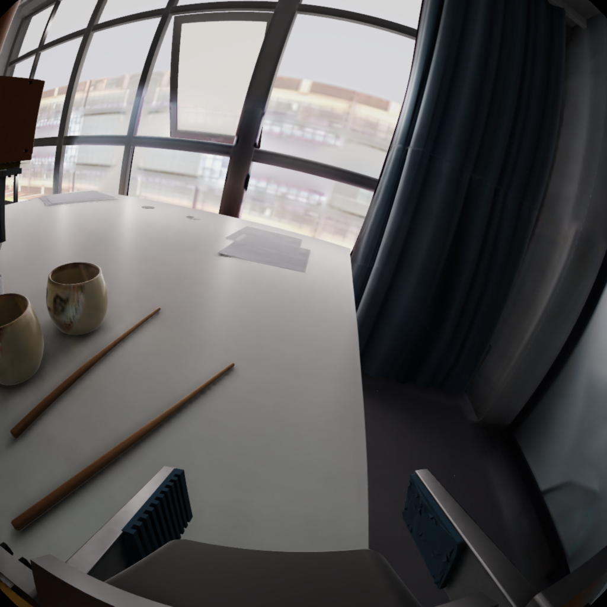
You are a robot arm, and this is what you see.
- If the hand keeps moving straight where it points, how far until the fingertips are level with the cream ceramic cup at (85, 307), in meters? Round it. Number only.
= 0.14
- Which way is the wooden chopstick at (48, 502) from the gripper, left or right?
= left
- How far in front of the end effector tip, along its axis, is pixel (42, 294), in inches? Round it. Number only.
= 7
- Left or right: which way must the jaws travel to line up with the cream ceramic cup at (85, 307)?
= left
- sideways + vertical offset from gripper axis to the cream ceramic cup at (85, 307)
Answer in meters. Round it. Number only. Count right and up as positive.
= -0.22, 0.08
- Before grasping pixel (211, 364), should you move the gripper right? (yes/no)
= No.
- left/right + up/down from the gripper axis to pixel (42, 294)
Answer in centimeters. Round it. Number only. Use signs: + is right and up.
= -35, 9
